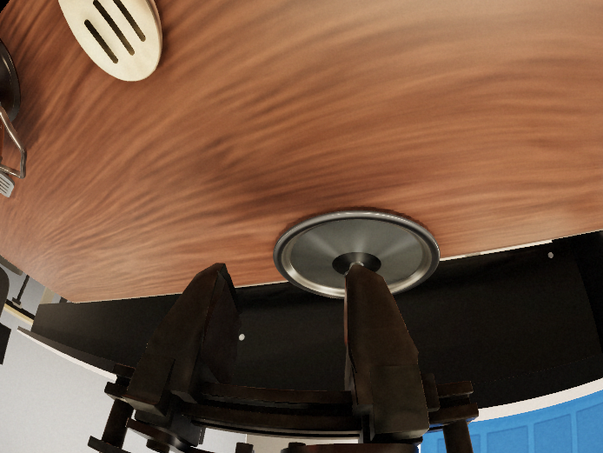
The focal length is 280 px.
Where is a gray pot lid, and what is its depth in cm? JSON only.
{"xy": [319, 248], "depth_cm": 15.5}
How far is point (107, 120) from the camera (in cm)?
8.2
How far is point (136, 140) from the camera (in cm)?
9.3
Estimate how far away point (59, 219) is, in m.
0.14
